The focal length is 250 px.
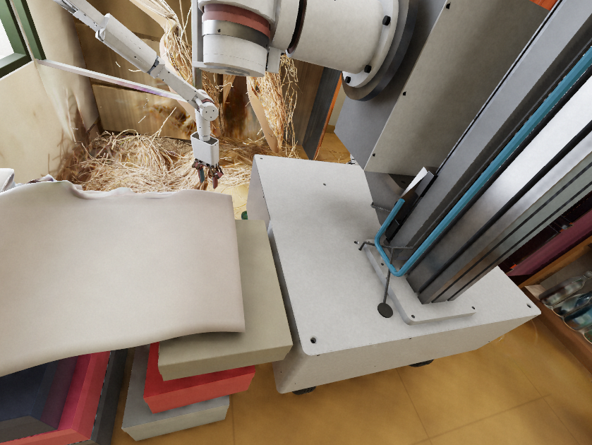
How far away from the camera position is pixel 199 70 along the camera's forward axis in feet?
2.736

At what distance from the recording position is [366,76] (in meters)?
0.391

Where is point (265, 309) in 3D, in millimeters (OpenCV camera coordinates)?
(-46, 134, 382)

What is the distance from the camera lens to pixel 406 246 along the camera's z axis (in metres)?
0.456

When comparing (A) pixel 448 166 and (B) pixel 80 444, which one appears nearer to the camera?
(A) pixel 448 166

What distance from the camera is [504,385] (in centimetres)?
82.8

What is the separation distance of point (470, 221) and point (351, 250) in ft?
0.732

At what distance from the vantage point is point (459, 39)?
35.3cm

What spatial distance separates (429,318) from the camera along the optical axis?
1.429ft

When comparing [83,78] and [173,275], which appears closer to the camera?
[173,275]

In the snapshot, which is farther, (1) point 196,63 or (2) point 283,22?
(1) point 196,63

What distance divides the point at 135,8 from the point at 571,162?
54.05 inches

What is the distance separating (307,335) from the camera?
374 millimetres

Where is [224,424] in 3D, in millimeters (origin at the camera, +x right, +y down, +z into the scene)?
(-167, 472, 578)

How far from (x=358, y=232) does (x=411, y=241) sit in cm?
15.3

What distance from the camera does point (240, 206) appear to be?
116.3cm

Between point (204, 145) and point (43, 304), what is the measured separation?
2.130ft

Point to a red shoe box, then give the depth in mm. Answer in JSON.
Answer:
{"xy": [204, 395], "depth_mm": 461}
